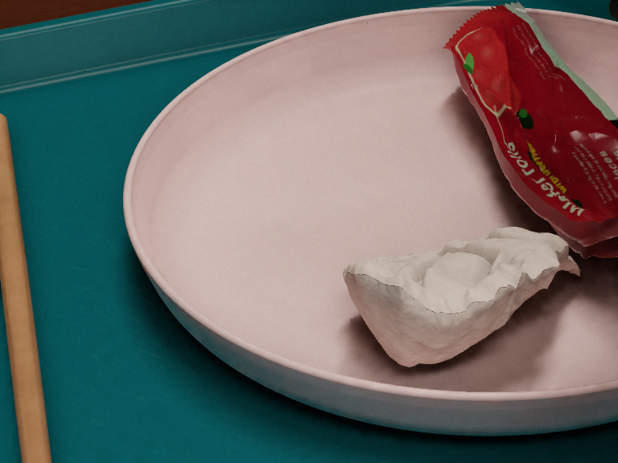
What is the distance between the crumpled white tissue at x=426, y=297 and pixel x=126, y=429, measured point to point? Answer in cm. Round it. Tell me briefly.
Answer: Just about 8 cm.
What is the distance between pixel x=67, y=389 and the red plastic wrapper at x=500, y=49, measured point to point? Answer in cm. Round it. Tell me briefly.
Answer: Just about 16 cm.
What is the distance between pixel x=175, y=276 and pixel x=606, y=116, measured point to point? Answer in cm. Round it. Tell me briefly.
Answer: Just about 13 cm.
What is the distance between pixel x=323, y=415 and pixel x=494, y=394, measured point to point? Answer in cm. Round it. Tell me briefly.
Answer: Just about 5 cm.
